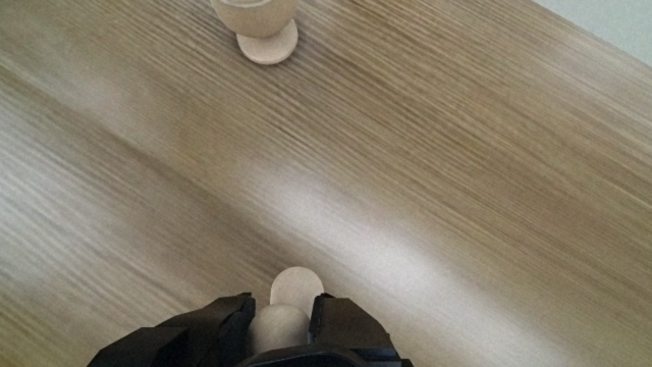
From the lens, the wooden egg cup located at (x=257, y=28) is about 15.5 centimetres away.
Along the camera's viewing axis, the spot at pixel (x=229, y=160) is 19.0 centimetres out.
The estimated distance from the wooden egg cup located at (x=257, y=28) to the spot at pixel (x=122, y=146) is 11.7 centimetres.
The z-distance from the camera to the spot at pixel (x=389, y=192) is 18.8 centimetres.
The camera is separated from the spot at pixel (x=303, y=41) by 20.1 centimetres.
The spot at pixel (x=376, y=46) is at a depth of 20.1 centimetres.
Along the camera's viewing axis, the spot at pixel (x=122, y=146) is 19.1 centimetres out.
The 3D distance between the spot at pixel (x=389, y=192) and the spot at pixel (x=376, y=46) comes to 10.0 centimetres.
